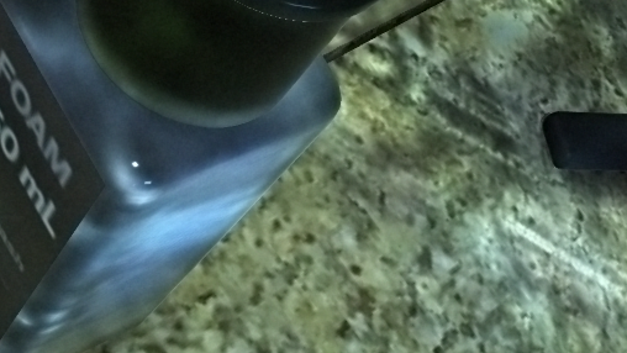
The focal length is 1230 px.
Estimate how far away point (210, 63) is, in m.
0.20
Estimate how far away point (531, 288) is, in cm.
40.3
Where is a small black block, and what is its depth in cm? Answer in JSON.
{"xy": [593, 136], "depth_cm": 42.8}
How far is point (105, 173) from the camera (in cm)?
21.0
